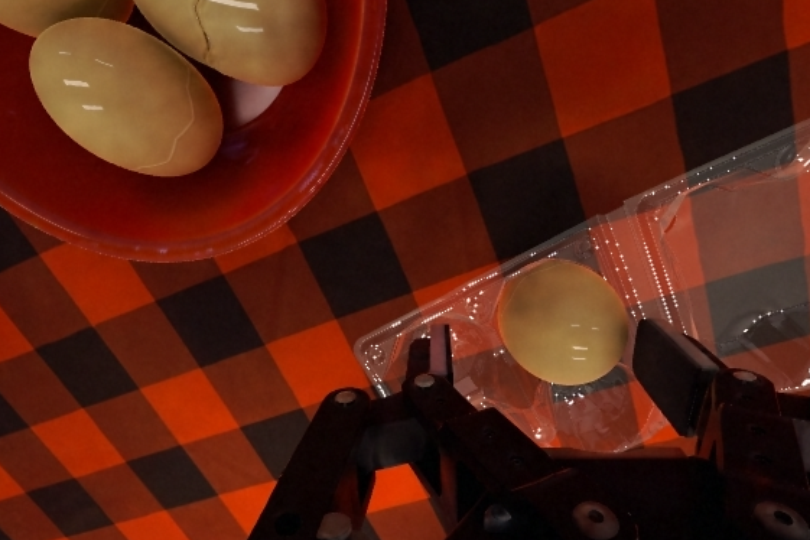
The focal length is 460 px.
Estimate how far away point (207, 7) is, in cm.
13.6
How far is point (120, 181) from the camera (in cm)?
18.2
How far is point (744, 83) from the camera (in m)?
0.172
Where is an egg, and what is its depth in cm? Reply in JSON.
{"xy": [556, 327], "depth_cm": 15.2}
